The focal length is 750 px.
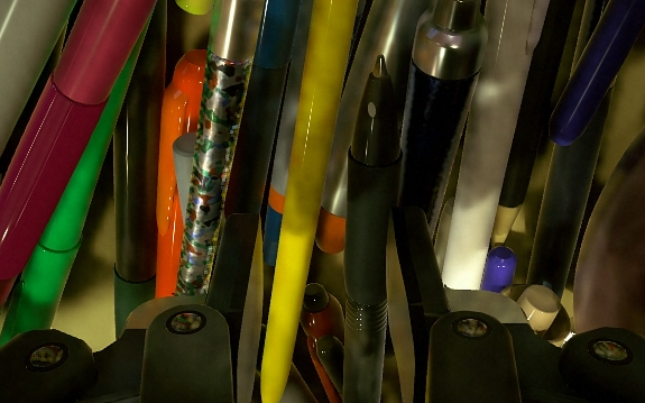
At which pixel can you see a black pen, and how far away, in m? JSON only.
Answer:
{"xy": [383, 181], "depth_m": 0.148}

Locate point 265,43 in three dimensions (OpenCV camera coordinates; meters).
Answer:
(-0.011, -0.030, 0.140)

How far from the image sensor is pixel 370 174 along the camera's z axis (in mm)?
147

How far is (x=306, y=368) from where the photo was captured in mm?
230

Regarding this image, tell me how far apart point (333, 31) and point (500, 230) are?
0.235 ft

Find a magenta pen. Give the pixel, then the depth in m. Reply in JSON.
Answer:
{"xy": [110, 8], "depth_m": 0.113}

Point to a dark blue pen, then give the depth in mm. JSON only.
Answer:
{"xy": [438, 115], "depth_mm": 142}

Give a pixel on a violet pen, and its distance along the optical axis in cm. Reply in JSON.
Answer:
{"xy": [605, 55], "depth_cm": 14.0}

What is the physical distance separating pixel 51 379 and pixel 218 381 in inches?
0.87

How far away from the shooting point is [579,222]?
18.1cm

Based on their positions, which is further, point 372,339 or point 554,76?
point 372,339

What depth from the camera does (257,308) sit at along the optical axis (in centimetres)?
13.9

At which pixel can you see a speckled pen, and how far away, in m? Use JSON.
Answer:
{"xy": [224, 104], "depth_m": 0.125}

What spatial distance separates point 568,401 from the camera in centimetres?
10.3

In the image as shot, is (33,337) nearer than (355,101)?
Yes

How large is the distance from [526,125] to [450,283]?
1.85 inches

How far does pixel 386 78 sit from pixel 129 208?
0.218 feet

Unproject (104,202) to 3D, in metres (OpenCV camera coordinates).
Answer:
(-0.052, 0.000, 0.179)

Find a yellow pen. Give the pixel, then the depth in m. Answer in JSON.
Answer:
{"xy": [300, 226], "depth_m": 0.161}

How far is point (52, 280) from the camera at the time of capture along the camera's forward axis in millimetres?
175

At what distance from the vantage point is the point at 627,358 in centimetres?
10.2

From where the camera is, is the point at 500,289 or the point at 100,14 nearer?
the point at 100,14

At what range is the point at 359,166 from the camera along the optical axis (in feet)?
0.481
